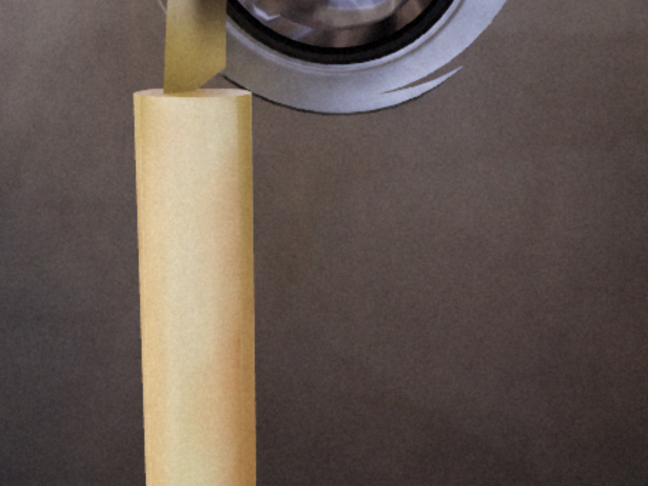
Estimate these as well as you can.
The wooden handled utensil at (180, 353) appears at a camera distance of 14.7cm.
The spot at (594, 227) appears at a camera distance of 38.7cm.
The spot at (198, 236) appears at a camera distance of 14.4cm.
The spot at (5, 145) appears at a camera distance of 37.9cm.
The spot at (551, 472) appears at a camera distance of 40.1cm.
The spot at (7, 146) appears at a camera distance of 37.9cm.
